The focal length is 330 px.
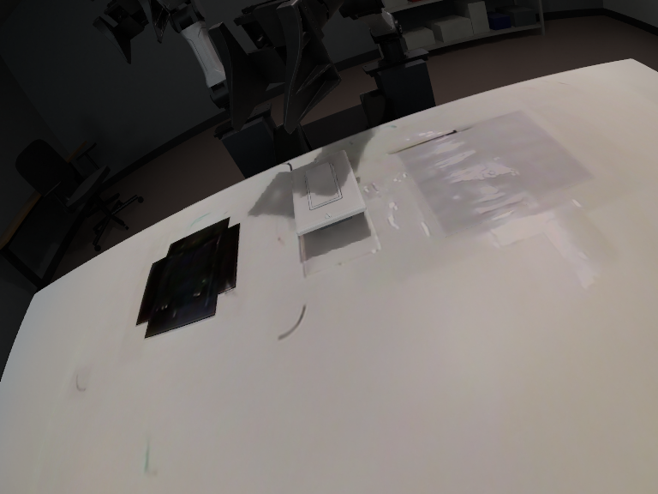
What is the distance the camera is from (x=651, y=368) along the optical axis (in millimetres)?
129

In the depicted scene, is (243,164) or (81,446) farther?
(243,164)

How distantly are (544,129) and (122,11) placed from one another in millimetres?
733

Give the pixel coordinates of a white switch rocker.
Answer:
(326, 188)

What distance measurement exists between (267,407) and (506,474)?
167 millimetres

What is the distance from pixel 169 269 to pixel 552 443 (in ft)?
1.376

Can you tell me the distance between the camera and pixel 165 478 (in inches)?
7.84

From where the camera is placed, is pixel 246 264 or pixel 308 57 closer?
pixel 308 57

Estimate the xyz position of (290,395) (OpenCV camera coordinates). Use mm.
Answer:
(-27, 107, 221)

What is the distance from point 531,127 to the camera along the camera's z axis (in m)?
0.317

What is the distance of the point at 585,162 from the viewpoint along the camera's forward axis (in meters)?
0.255

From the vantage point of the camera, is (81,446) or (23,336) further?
(23,336)

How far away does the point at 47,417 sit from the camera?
287mm

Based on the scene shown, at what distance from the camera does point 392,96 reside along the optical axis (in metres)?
0.880

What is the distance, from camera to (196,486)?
0.190m

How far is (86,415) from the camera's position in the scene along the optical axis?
26.9cm

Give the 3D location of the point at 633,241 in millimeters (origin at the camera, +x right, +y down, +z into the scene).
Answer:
(244, -4, 186)

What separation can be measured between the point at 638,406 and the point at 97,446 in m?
0.453
